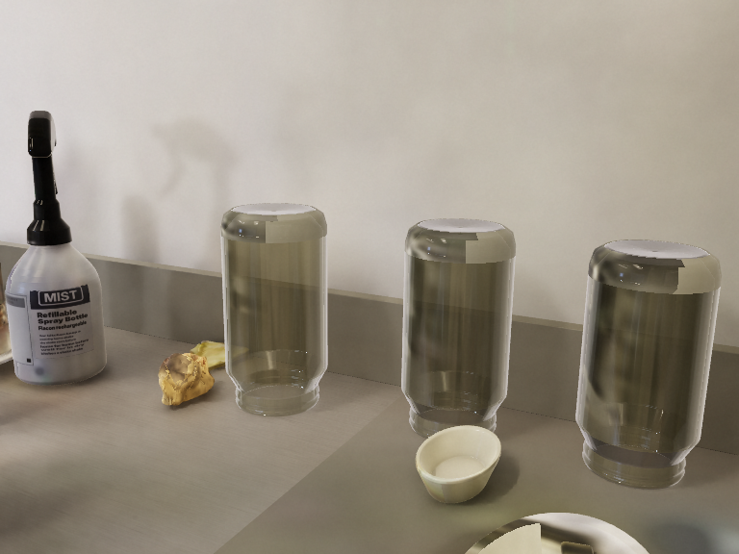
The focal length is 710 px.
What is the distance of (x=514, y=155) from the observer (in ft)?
2.40

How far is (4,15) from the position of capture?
40.50 inches

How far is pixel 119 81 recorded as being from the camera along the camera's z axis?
0.95m

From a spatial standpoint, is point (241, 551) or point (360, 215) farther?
point (360, 215)

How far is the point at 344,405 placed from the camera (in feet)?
2.54

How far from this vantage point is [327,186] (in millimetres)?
840

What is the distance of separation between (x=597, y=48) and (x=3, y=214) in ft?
3.02

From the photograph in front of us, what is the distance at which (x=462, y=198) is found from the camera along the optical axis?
0.77 metres

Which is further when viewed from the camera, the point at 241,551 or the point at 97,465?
the point at 97,465

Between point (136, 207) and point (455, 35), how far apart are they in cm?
51.0

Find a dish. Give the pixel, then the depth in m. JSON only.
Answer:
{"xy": [453, 480], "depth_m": 0.563}

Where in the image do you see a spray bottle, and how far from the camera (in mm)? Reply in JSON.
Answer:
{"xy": [53, 276], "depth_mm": 792}

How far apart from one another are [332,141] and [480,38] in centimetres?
20.6

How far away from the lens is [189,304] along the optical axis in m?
0.95

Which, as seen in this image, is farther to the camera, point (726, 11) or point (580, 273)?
point (580, 273)

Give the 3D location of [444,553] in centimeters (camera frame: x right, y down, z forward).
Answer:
(5.5, 20.3, 51.9)

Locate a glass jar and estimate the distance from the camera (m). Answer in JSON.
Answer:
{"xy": [276, 242], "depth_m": 0.686}

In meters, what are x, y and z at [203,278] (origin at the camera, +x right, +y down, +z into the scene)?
(-0.218, 0.002, 0.930)

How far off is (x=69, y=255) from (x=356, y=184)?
0.34 metres

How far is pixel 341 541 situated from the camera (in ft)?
1.75
